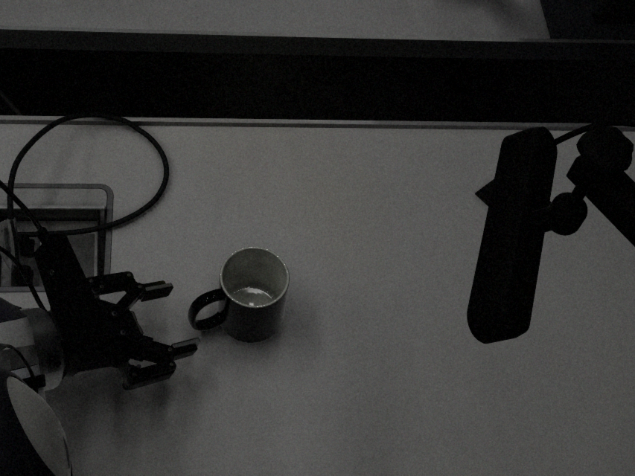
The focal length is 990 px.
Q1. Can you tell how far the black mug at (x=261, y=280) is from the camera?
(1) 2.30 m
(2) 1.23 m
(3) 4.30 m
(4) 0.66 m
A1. 2

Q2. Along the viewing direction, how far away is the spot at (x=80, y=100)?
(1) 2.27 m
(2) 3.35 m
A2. 1

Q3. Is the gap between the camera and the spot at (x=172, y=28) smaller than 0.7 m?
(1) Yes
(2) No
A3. 2

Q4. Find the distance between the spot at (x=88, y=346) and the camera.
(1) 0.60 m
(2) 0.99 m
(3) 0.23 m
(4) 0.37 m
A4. 2

